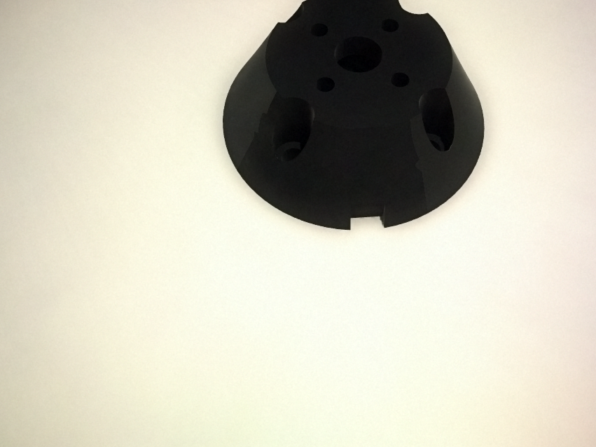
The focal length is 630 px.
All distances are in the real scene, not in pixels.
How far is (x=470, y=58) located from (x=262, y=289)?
9.5 centimetres

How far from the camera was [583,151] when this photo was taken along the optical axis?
0.173 meters

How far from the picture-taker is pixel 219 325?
0.150m

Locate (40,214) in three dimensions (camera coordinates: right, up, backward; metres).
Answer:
(-0.068, 0.002, -0.165)

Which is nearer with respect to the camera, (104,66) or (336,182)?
(336,182)

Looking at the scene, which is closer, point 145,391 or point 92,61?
point 145,391

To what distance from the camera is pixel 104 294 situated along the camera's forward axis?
154 mm

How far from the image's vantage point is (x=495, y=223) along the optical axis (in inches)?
6.40

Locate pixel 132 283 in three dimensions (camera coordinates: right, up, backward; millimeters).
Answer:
(-41, -15, -156)

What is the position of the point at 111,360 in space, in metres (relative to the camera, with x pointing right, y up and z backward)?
(-0.043, -0.032, -0.146)

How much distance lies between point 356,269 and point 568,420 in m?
0.057

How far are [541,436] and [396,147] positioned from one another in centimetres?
7.2

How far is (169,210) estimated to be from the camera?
0.166 meters

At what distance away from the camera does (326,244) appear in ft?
0.526

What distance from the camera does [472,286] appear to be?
15.4 centimetres

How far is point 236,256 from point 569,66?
113mm

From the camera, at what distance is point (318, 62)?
15.7 cm

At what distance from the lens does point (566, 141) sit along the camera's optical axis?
0.174 metres

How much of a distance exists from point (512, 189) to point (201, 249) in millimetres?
83

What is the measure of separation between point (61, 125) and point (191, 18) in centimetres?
5.4
